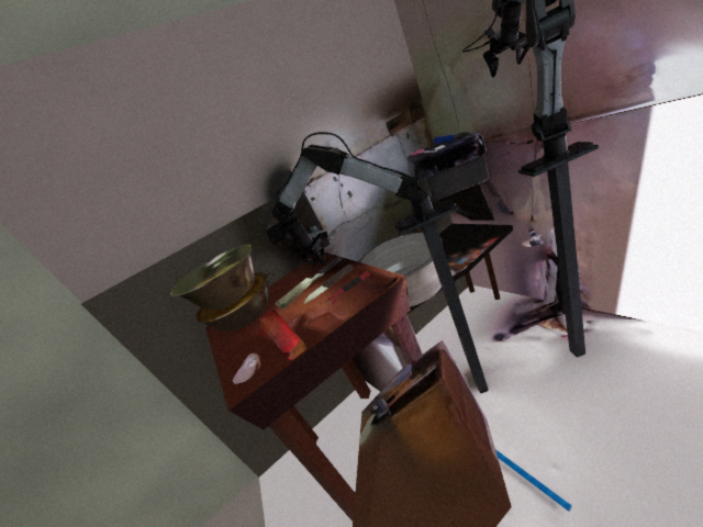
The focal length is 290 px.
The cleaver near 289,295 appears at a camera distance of 1.112 meters.
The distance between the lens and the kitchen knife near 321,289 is 1.033 meters.
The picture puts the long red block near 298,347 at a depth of 0.770 meters.
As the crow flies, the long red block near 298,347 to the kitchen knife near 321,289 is 0.296 meters.
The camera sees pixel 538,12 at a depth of 0.733 meters.
